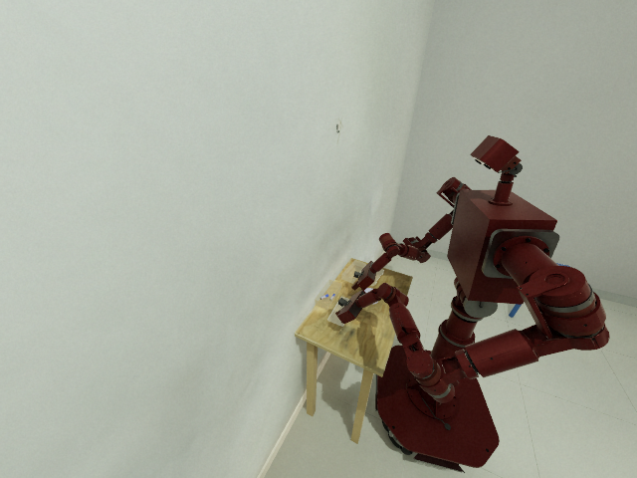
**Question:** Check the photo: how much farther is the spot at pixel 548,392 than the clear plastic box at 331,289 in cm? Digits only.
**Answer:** 23

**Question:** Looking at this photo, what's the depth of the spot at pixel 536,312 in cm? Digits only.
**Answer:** 50

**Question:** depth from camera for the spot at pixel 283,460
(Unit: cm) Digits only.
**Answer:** 122

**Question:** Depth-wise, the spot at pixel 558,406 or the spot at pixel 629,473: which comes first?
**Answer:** spot at pixel 629,473

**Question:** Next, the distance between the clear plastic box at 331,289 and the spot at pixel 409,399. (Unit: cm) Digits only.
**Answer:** 71

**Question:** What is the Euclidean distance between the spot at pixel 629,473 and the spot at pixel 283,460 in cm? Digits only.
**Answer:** 174

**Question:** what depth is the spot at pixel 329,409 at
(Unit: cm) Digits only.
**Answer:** 143

